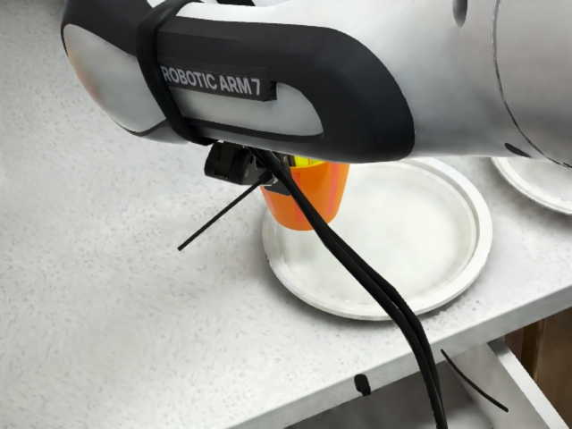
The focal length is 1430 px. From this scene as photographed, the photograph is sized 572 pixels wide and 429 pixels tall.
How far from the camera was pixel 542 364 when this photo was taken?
1.17m

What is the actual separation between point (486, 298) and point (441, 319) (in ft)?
0.13

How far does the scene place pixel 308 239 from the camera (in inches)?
44.00

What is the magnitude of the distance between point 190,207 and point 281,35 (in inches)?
23.73

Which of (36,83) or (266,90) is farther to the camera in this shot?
(36,83)

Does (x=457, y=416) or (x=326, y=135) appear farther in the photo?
(x=457, y=416)

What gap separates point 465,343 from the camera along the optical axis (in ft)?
3.49

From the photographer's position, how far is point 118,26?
25.81 inches

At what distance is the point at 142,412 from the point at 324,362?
0.446 feet

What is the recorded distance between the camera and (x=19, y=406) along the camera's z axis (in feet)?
3.36

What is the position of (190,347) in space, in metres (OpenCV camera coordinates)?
(-0.070, 0.098, 1.053)

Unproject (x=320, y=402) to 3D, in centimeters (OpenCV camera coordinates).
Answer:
(2.5, 13.6, 103.1)

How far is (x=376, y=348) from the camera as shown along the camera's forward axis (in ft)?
3.42

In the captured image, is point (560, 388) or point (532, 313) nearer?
point (532, 313)

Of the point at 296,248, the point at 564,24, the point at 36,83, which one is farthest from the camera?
the point at 36,83

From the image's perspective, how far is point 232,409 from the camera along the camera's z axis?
3.318 feet

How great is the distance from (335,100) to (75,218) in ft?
2.10

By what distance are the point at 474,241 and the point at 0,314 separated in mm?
365

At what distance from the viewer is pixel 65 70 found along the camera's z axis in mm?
1280

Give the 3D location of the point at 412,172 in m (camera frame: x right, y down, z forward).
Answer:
(0.102, -0.033, 1.147)

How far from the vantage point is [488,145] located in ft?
1.75

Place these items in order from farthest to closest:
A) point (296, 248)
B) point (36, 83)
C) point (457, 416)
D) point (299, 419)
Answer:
point (36, 83)
point (457, 416)
point (296, 248)
point (299, 419)

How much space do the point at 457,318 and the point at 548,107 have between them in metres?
0.59
